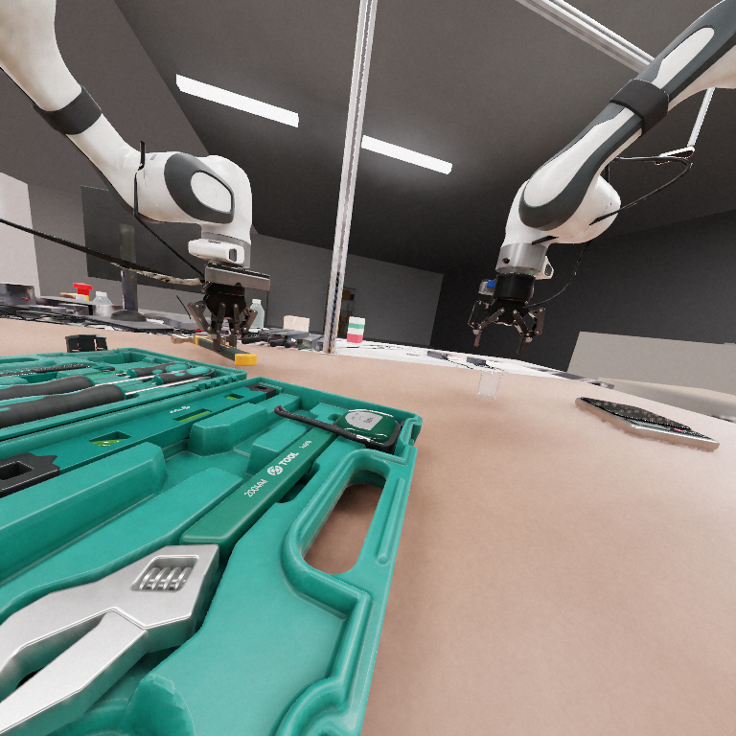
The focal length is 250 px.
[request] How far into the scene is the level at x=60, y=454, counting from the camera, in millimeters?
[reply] 159 millimeters
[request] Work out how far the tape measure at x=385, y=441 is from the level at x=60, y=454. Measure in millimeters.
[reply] 229 millimeters
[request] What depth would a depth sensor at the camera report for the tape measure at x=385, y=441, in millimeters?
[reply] 239 millimeters
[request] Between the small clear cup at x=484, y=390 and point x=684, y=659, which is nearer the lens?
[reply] point x=684, y=659
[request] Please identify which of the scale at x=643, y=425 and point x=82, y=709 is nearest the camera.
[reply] point x=82, y=709
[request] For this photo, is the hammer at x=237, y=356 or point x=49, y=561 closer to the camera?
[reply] point x=49, y=561
